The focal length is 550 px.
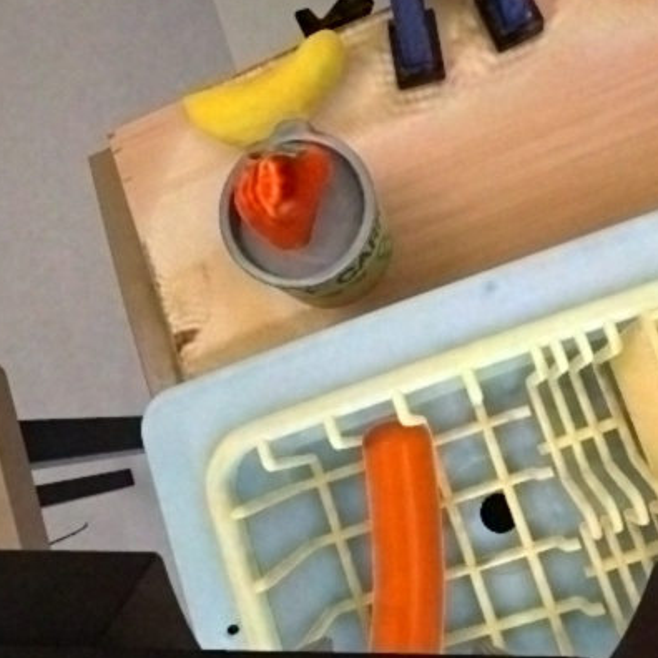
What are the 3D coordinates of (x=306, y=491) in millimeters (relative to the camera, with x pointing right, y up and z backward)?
(-9, -72, -245)

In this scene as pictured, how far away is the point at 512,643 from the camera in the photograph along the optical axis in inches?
8.42

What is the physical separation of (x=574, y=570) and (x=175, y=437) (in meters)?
0.166

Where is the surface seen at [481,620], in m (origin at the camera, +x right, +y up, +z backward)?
(0.064, -0.121, -0.218)

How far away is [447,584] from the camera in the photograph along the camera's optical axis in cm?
22.4

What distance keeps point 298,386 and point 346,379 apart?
18 millimetres

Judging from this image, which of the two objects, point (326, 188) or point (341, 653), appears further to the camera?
point (326, 188)

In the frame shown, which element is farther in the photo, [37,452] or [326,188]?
[37,452]

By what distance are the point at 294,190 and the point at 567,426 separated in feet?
0.439

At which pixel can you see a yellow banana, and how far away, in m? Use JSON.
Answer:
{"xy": [319, 58], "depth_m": 0.278}

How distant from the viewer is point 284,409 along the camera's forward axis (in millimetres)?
190

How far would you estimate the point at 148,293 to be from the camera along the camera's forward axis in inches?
12.89

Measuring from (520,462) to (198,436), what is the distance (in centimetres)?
13.0

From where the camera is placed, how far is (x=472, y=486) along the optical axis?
228mm

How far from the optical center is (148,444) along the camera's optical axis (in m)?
0.209

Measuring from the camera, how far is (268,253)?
9.55 inches

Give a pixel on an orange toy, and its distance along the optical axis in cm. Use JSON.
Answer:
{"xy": [401, 476], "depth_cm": 19.9}

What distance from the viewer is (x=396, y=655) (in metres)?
0.038

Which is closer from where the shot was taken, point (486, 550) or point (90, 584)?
point (90, 584)
